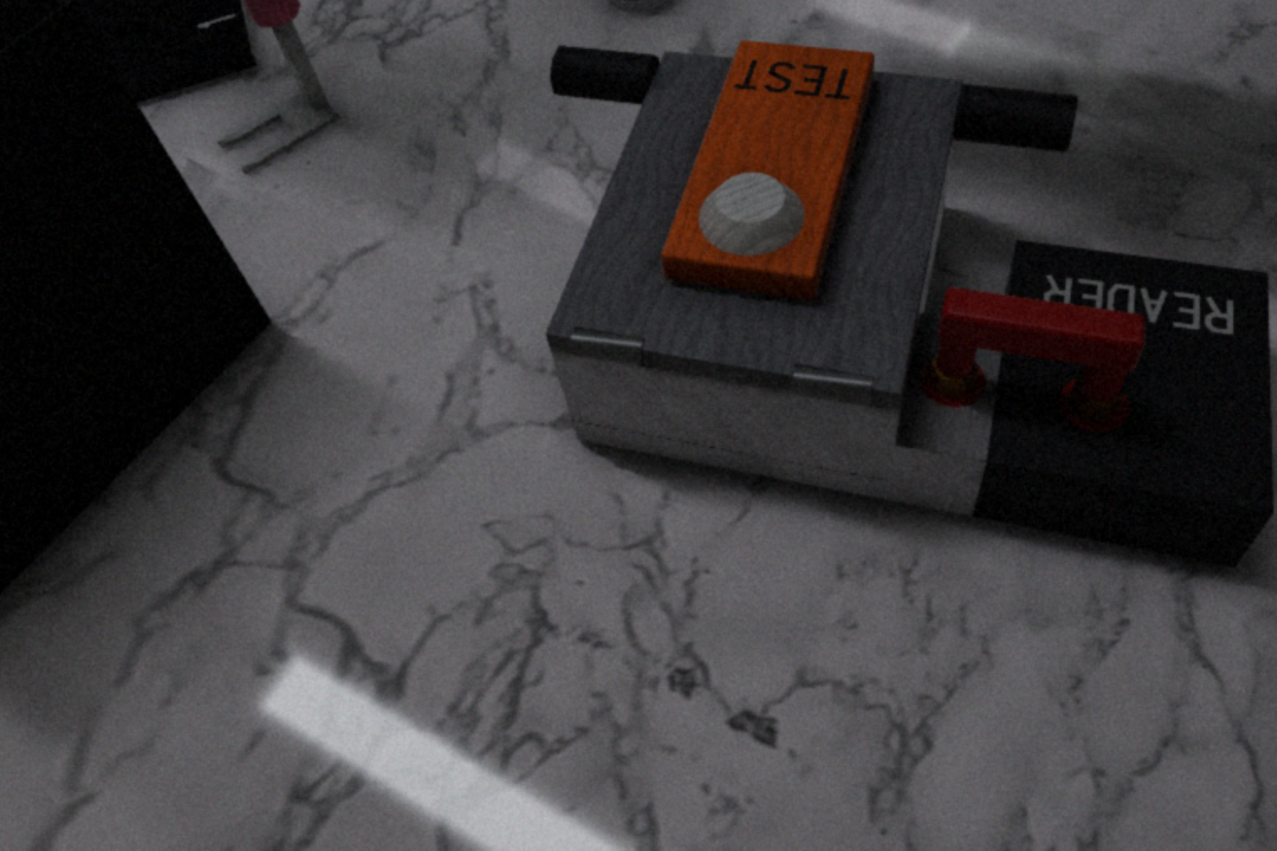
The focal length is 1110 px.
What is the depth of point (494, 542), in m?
0.359
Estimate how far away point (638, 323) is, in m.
0.327
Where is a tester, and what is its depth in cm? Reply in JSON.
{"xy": [784, 232], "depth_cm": 32.1}
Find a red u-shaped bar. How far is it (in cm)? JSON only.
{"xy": [1068, 339], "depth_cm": 29.5}
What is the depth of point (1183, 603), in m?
0.321
